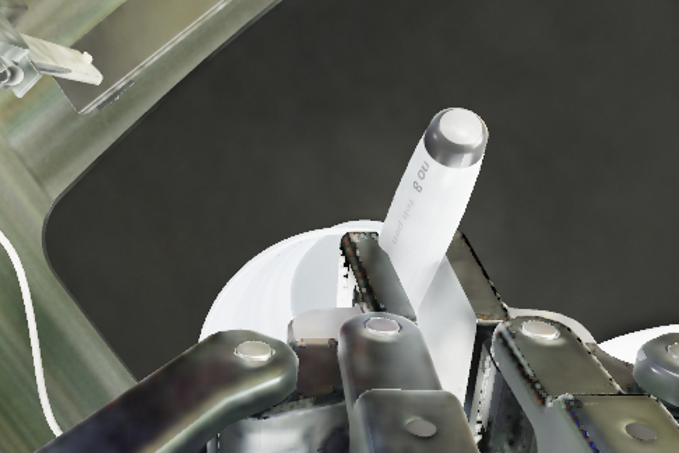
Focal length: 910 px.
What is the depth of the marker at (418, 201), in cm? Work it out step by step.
True size ≈ 1.1 cm
Endpoints: (395, 191), (459, 219)
Apparent size = sqrt((459 - 395)^2 + (219 - 191)^2) = 70 px
Distance = focal length * true size / apparent size = 910 * 1.1 / 70 = 14.3 cm
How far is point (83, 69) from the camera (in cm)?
47.8
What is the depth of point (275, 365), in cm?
11.9
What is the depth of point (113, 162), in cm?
39.1
